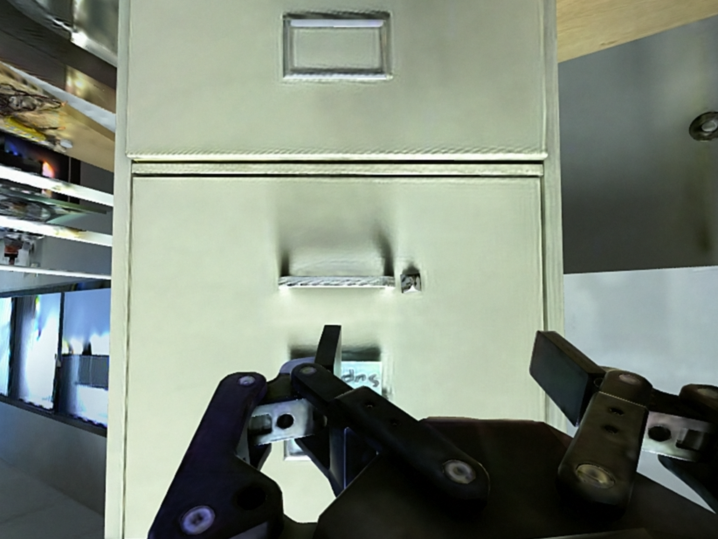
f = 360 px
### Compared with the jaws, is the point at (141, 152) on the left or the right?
Left.

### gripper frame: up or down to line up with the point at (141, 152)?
Up.

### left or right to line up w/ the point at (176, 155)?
Left.

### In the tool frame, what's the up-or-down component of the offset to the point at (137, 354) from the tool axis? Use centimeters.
6.7 centimetres down.

